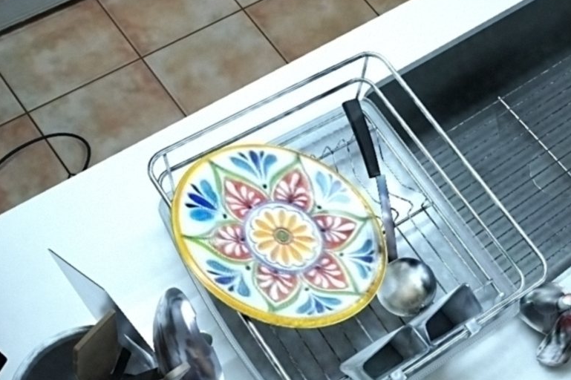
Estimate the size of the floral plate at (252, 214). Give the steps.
Actual span ≈ 26.2 cm
Opposite edges: (177, 185), (380, 287)
Span in the image = sqrt((380 - 177)^2 + (287 - 185)^2) = 227 px
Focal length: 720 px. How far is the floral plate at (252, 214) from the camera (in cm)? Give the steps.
Depth = focal length * actual span / span in the image = 720 * 26.2 / 227 = 83.1 cm
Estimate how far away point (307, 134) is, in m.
1.032
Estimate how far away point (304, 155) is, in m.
0.936
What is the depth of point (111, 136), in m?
2.075
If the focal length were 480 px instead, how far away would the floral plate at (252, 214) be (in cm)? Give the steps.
Depth = focal length * actual span / span in the image = 480 * 26.2 / 227 = 55.4 cm
